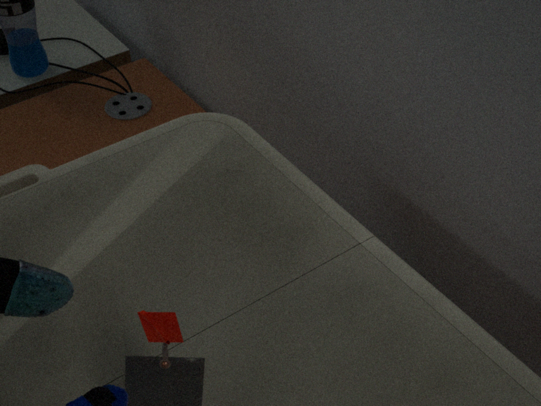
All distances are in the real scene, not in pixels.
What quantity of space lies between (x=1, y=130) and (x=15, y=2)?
0.21 m

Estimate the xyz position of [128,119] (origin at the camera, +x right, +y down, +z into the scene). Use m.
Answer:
(-0.237, -0.138, 1.181)

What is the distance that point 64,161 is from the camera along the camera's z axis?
3.626 feet

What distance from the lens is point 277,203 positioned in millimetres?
699

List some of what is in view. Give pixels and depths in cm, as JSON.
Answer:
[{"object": "metal plate", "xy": [184, 383], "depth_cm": 40.0}]

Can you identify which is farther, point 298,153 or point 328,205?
point 298,153

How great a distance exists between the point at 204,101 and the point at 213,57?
11.7cm

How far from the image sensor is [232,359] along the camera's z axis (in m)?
0.57

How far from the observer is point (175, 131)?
78.3 cm

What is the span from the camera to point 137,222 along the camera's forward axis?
2.229 ft

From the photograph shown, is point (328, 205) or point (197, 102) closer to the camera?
point (328, 205)

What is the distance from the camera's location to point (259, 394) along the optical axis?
1.780 ft

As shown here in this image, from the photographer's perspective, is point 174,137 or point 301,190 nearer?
point 301,190

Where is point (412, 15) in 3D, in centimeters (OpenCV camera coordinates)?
(14.6, -19.3, 73.2)

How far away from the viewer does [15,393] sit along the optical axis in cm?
54.5

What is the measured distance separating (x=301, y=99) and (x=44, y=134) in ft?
1.48

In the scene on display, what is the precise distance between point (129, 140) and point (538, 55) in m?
0.42

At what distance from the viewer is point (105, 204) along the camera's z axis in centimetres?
69.8
